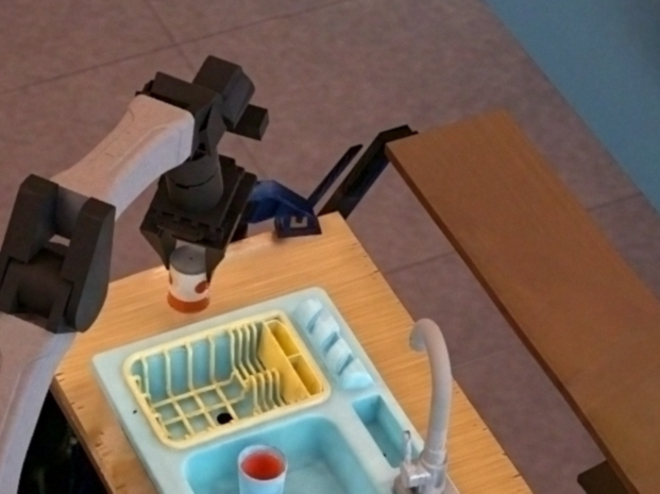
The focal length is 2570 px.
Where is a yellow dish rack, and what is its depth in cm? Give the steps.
Location: (299, 372)
Endpoints: (139, 407), (308, 350)
Apparent span = sqrt((308 - 139)^2 + (407 - 350)^2) = 178 px
Actual span: about 18.9 cm
Distance = focal length * actual span / apparent span = 2570 * 18.9 / 178 = 272.9 cm
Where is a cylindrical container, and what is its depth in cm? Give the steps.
Location: (183, 300)
Endpoints: (167, 288), (210, 291)
Apparent span = sqrt((210 - 167)^2 + (291 - 288)^2) = 43 px
Actual span: about 4.5 cm
Distance = focal length * actual span / apparent span = 2570 * 4.5 / 43 = 269.0 cm
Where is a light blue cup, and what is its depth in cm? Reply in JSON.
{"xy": [276, 483], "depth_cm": 250.8}
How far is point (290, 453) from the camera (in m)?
2.593
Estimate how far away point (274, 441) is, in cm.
257.3
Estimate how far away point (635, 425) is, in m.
2.581
